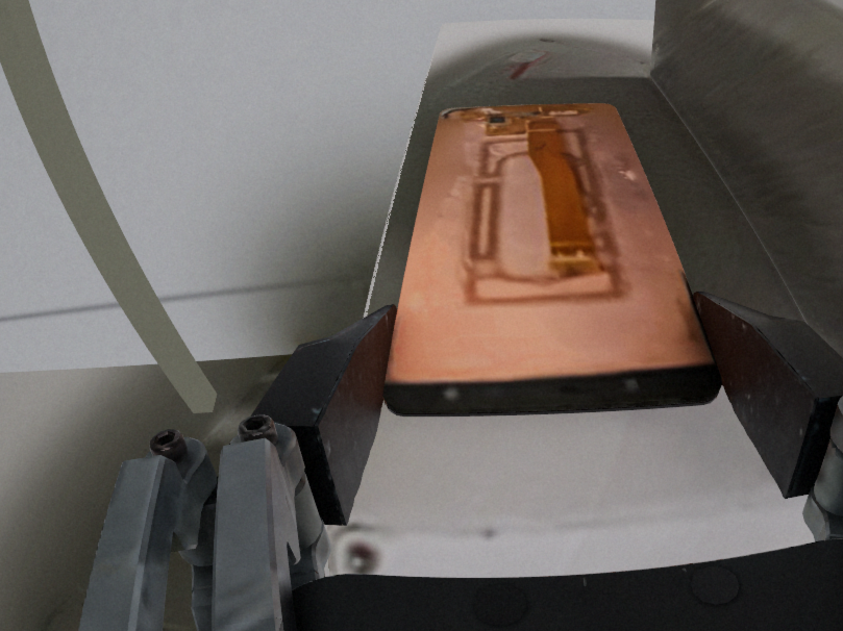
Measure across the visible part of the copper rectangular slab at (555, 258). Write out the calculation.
Real span ≈ 7.3 cm
Edge pixels: (406, 264), (678, 254)
Span in the image = √((678 − 406)² + (264 − 254)²) = 272 px
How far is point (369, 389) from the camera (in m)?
0.102
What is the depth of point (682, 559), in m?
0.097
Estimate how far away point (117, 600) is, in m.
0.034
